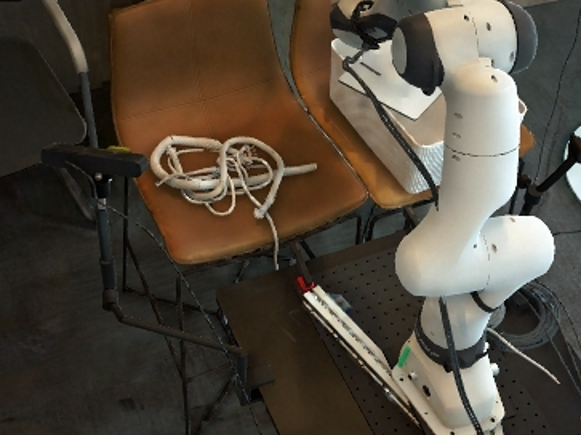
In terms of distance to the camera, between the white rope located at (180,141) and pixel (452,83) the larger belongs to the white rope located at (180,141).
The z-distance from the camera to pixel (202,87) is 7 ft.
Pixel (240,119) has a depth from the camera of 7 ft.
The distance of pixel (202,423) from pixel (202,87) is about 3 ft.
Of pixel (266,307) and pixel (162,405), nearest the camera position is pixel (266,307).
